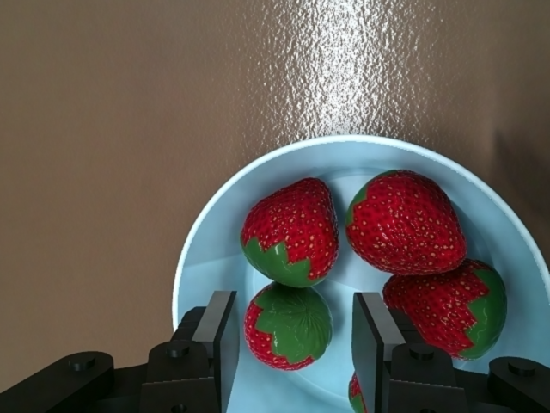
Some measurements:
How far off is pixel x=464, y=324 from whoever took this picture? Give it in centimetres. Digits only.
16.0
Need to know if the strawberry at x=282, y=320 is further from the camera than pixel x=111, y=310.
no
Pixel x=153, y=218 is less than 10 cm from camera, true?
no
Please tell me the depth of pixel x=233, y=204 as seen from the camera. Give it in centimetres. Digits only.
17.7
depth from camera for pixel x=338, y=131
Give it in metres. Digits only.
0.200
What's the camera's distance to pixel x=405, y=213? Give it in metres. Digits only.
0.160
